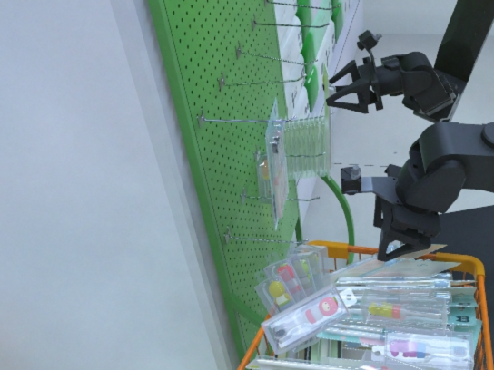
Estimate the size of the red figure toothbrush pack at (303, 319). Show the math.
True size: about 14.2 cm
Edges: (268, 340), (352, 292)
Size in pixels = sqrt((352 - 268)^2 + (340 - 292)^2) = 97 px
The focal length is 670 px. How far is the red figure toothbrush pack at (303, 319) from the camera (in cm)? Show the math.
Distance from the camera = focal length * true size / size in pixels = 670 * 14.2 / 97 = 98.1 cm
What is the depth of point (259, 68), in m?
1.570
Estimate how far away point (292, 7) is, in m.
2.071
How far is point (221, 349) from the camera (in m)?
1.501
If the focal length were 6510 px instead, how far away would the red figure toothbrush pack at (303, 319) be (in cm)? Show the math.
Distance from the camera = focal length * true size / size in pixels = 6510 * 14.2 / 97 = 953.0 cm
